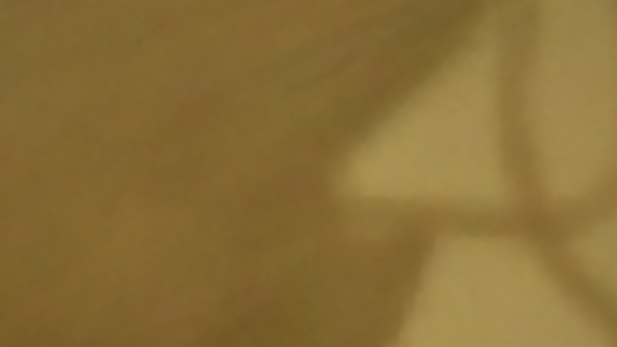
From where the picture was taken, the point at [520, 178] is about 0.712 m away.
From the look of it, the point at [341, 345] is 0.701 m from the camera.
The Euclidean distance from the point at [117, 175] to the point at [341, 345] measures 0.098 m.
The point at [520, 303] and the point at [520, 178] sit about 0.040 m from each other.
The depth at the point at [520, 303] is 0.691 m.
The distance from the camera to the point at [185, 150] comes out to 0.751 m.
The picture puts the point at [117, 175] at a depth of 0.754 m.
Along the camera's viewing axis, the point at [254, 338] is 0.710 m out.
